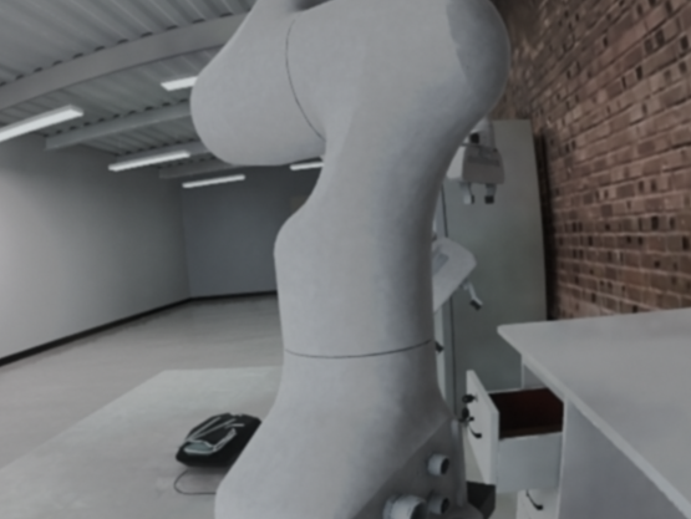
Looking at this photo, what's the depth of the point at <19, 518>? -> 1.5 metres.
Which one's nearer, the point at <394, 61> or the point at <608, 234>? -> The point at <394, 61>.
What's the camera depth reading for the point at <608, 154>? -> 1.6 metres.
